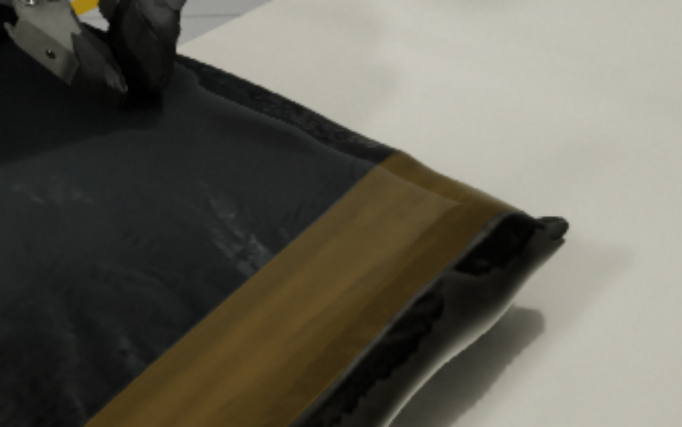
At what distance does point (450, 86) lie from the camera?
2.468 feet

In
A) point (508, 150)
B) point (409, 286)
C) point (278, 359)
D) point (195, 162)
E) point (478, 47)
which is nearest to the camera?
point (278, 359)

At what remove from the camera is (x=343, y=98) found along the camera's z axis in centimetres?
73.9

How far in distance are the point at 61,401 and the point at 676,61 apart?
40.4 cm

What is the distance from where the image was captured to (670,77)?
0.767 metres

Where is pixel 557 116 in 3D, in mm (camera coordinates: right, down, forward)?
(97, -43, 734)

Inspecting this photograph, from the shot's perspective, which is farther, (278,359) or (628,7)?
(628,7)

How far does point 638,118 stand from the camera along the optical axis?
2.413 ft

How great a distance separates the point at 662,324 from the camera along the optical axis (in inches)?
24.10

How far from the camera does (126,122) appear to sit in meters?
0.614

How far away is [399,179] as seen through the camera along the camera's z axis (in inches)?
23.20

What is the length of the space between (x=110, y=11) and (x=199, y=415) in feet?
0.731

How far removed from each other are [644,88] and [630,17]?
7.1cm

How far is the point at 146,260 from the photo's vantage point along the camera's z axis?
544 millimetres

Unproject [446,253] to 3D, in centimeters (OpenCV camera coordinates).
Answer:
(3.6, 1.4, 55.5)

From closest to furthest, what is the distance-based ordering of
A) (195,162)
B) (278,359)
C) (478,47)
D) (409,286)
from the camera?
(278,359) → (409,286) → (195,162) → (478,47)

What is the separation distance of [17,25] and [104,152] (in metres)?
0.062

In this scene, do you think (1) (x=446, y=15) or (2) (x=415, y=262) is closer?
(2) (x=415, y=262)

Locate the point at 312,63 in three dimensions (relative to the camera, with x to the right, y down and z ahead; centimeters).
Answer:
(-1.3, -7.0, 76.4)

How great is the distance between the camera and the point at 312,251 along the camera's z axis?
1.808ft

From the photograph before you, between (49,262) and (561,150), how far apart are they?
0.855 ft

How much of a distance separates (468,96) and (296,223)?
20.2 cm
